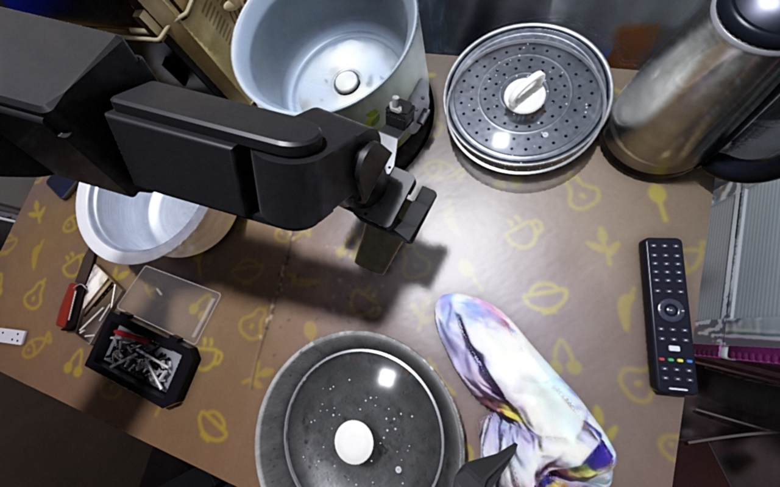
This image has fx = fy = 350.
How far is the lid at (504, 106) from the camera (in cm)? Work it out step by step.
Physical size ≈ 22.2 cm
Edges: (446, 106), (606, 106)
Apparent size = 606 - 446 = 160 px
Depth = focal length · physical size / apparent size = 350 · 22.2 / 160 = 48.6 cm
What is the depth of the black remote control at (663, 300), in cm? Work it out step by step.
Physical size ≈ 19.5 cm
Edges: (657, 238), (674, 393)
Apparent size = √((674 - 657)² + (393 - 238)²) = 156 px
Depth = focal length · physical size / apparent size = 350 · 19.5 / 156 = 43.8 cm
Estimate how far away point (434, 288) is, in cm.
54.0
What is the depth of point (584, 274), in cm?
50.2
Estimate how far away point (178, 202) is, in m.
0.671
